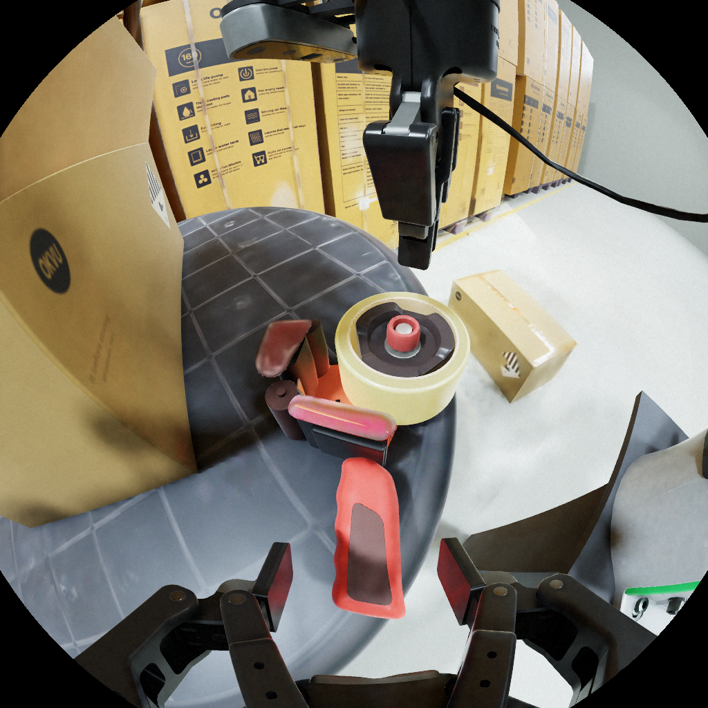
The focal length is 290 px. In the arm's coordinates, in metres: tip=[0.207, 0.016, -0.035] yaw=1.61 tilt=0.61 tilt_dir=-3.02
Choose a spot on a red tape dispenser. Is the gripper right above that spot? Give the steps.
Red tape dispenser: at (297, 397)
Spot straight below the gripper: (366, 553)
Gap right in the image ~ -0.039 m
Gap up in the image ~ 0.091 m
Image right, in the arm's axes = (cos(yaw), sin(yaw)) = (cos(1.61), sin(1.61)) = (-0.039, 0.999)
Image up, in the arm's axes = (-sin(yaw), cos(yaw)) = (-0.999, -0.039)
Move = gap right * image right + gap up * image up = -0.039 * (-0.039, 0.999) + 0.091 * (-0.999, -0.039) = (-0.089, -0.043) m
New position = tip + move = (0.207, 0.016) + (-0.089, -0.043) = (0.118, -0.027) m
Distance to move = sqrt((-0.089)**2 + (-0.043)**2) = 0.099 m
Lined up (within 0.02 m)? 0.099 >= 0.02, so no
